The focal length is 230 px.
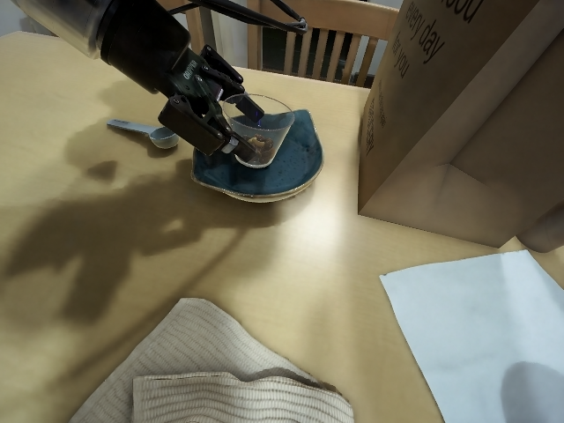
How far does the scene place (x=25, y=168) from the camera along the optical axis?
0.32 meters

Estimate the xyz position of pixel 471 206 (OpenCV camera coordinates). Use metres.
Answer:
(0.225, -0.006, 0.270)

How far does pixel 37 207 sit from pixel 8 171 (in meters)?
0.10

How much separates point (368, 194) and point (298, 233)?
0.329 ft

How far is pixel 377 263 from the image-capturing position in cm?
26.4

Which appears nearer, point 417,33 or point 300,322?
point 300,322

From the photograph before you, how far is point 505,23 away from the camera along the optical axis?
14.2 centimetres

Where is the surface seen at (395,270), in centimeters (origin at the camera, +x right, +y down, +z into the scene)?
(13.0, 6.8, 26.0)

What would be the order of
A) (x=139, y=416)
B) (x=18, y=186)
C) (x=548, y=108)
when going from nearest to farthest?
(x=139, y=416) < (x=548, y=108) < (x=18, y=186)

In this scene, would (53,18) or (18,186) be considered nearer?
(53,18)

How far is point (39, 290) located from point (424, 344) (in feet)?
1.25

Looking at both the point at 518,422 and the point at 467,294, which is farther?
the point at 467,294

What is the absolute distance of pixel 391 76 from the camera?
305mm

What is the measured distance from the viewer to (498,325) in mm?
227

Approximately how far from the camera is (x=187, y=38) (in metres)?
0.22

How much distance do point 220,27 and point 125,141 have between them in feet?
4.51

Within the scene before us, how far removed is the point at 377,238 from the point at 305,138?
0.19 m

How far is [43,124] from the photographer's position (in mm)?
385

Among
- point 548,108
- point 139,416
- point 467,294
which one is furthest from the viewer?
point 467,294

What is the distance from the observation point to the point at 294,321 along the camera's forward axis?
0.730ft

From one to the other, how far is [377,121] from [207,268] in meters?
0.30

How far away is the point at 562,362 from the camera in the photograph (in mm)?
210

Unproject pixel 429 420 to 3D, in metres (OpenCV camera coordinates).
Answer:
(0.120, 0.170, 0.184)
